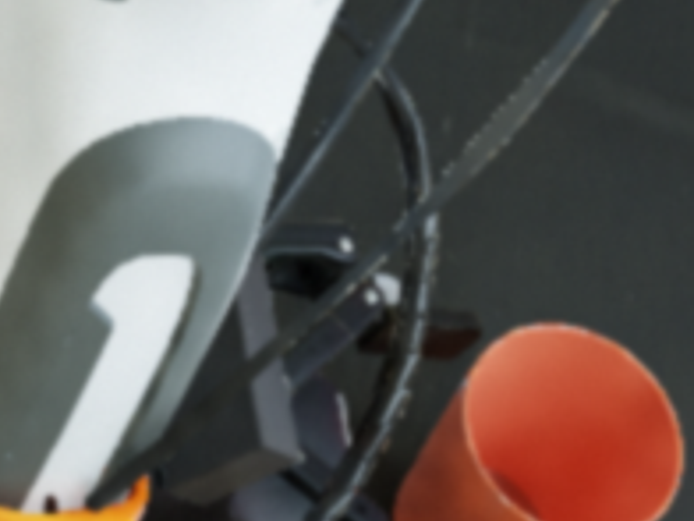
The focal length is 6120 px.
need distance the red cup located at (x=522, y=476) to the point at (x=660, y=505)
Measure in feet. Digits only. 0.3
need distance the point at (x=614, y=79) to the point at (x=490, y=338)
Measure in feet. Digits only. 0.4
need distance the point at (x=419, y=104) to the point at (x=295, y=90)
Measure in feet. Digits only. 1.7
